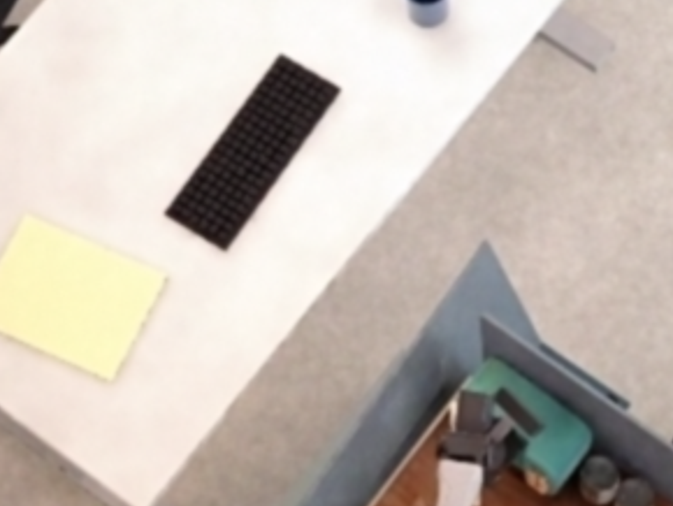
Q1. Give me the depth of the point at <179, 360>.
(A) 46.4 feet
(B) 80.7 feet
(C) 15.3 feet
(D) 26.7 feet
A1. C

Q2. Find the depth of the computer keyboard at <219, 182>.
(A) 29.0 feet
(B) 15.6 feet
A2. B

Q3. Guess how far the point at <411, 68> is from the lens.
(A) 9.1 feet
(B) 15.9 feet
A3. B

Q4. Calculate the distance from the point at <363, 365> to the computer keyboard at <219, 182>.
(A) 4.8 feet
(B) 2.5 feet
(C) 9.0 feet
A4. B

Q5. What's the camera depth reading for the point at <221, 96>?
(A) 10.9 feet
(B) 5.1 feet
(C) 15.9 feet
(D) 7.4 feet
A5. C

